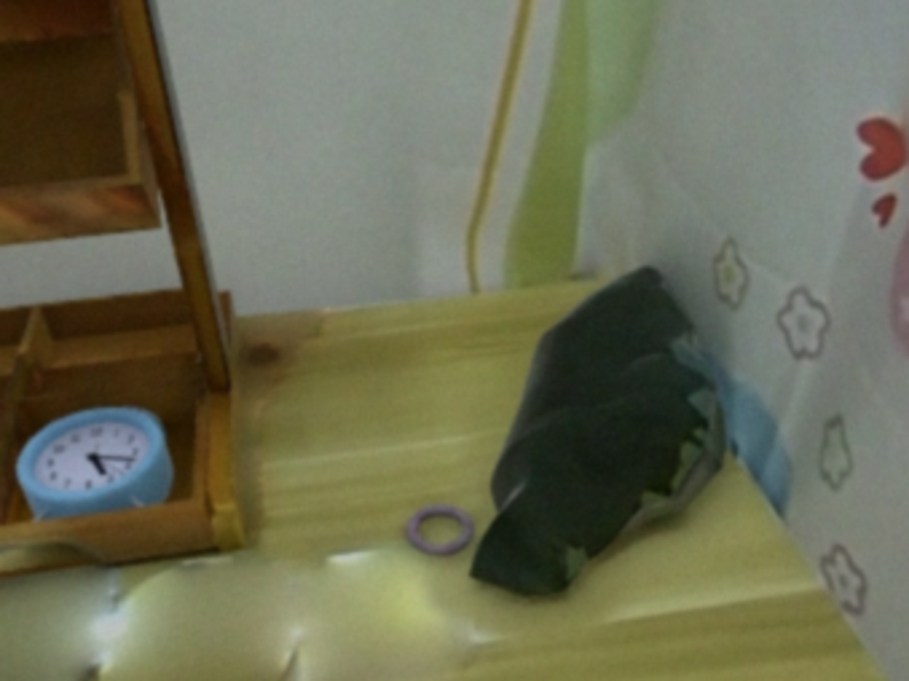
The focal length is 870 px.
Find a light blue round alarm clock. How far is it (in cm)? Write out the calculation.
Location: (100, 473)
Edge pixels: (16, 471), (168, 450)
Size in pixels = sqrt((168 - 16)**2 + (471 - 450)**2) = 153 px
Actual size ~ 8.9 cm
Distance from the camera = focal length * actual size / size in pixels = 870 * 8.9 / 153 = 50.6 cm
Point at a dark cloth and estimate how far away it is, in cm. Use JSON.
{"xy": [593, 414], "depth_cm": 50.2}
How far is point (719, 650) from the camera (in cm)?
45.9
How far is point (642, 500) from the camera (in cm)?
50.1
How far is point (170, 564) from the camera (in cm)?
52.0
